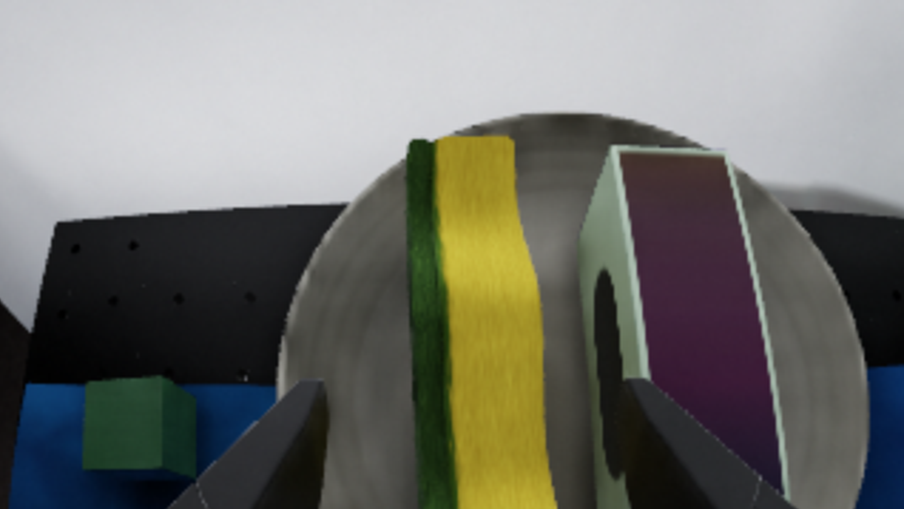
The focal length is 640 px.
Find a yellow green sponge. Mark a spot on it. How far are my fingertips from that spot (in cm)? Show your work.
Where the fingertips would meet: pixel (474, 401), depth ~ 11.7 cm
Yellow green sponge: pixel (470, 277), depth ~ 14.9 cm
Forward = object depth - fingertip depth = 14.9 - 11.7 = 3.2 cm
Right of the fingertips ~ 0.0 cm
Down from the fingertips ~ -2.5 cm
Distance = sqrt(forward**2 + right**2 + down**2) = sqrt(3.2**2 + 0.0**2 + (-2.5)**2) = 4.1 cm
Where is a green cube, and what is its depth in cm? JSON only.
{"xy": [123, 445], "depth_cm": 18.3}
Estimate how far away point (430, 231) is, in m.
0.17
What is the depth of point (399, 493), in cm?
20.5
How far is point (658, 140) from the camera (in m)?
0.23
